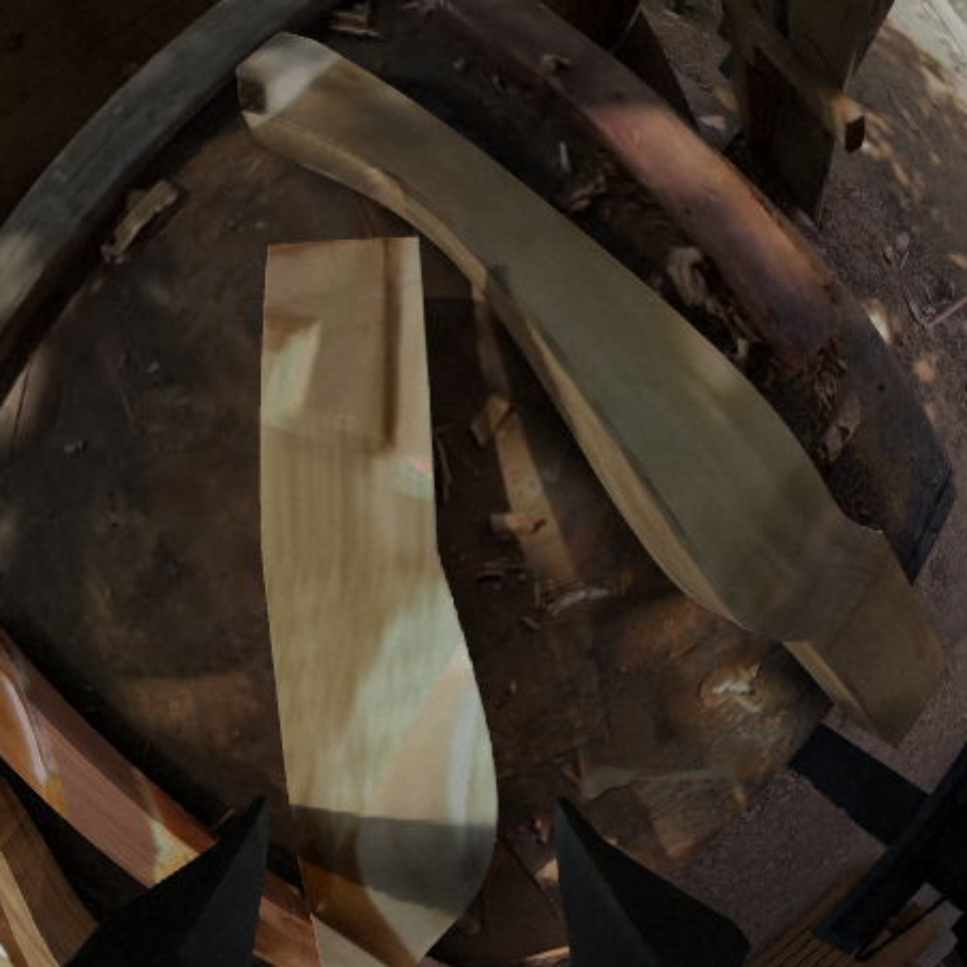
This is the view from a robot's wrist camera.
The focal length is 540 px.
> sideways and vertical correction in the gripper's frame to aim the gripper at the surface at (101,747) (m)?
Go 0.147m left and 0.020m down.
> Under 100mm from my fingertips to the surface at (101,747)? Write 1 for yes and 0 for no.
0
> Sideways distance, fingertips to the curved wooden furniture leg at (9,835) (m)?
My estimate is 0.222m left.
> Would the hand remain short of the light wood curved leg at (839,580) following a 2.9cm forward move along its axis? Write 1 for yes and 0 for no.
0
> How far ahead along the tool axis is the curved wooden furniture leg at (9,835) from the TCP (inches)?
It's 2.4in.
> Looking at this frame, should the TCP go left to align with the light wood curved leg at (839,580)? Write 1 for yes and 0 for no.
0
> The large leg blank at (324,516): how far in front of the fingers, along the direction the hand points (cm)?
Estimated 1.0cm.
